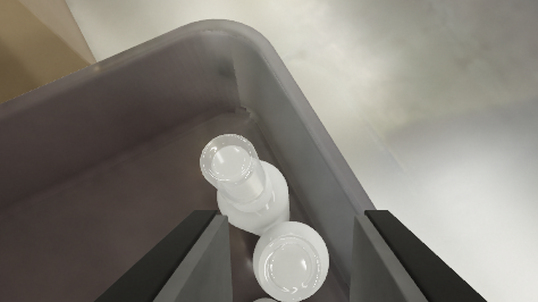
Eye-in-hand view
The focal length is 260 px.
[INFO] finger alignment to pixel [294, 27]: right by 0.1 inches, up by 5.3 inches
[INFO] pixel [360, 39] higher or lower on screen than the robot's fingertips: higher
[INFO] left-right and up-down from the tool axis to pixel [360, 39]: right by 3.1 inches, up by 4.7 inches
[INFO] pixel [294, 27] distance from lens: 11.8 inches
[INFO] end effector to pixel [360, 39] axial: 10.1 inches
